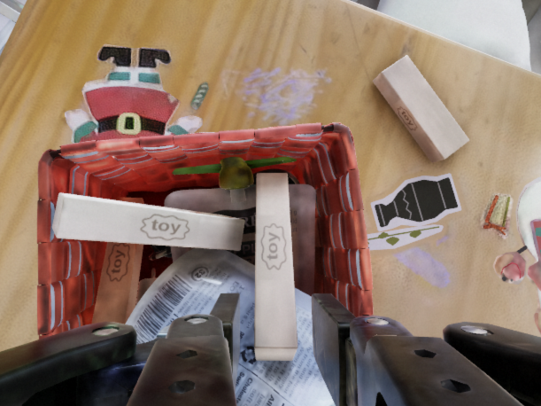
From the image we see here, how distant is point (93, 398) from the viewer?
0.206ft

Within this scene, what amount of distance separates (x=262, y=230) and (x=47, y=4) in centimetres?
22.3

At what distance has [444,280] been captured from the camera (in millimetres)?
243

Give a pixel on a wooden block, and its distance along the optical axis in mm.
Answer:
(160, 222), 130 mm

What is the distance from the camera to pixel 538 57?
871mm

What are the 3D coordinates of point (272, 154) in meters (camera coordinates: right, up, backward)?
(0.001, 0.028, -0.189)

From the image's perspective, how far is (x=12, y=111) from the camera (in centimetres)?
20.6

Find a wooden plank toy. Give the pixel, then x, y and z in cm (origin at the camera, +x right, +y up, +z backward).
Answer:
[413,105], at (9.9, 6.8, -23.1)

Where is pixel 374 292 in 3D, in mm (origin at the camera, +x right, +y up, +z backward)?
(72, -61, -235)

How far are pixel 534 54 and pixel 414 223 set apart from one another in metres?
0.94

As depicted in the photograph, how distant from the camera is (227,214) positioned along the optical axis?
6.86 inches

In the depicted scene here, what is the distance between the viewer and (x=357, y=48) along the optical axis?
0.24m

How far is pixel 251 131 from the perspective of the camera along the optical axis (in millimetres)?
140

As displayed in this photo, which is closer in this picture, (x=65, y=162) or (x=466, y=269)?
(x=65, y=162)

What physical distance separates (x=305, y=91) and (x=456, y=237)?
151mm

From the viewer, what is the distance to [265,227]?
0.14 metres

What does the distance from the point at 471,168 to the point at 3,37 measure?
52.8cm

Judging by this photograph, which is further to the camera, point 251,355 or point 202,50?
point 202,50

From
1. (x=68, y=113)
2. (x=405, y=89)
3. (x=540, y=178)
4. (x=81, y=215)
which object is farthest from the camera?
(x=540, y=178)
